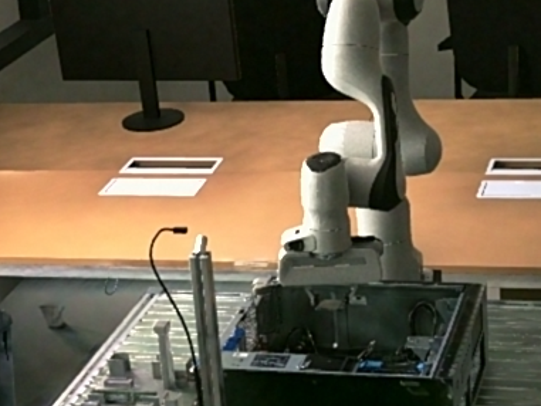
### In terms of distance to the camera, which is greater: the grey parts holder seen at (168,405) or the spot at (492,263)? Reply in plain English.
I think the spot at (492,263).

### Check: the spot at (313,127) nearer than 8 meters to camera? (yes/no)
yes

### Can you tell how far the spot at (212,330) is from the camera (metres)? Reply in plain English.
The camera is 2.54 meters from the spot at (212,330).

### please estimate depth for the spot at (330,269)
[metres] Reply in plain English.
Approximately 2.98 meters.

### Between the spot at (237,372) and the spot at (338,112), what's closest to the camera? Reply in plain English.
The closer one is the spot at (237,372).

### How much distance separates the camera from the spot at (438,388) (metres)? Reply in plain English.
I'd say 2.67 meters.

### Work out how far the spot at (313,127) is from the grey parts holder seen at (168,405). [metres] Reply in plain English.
Around 1.91 meters.

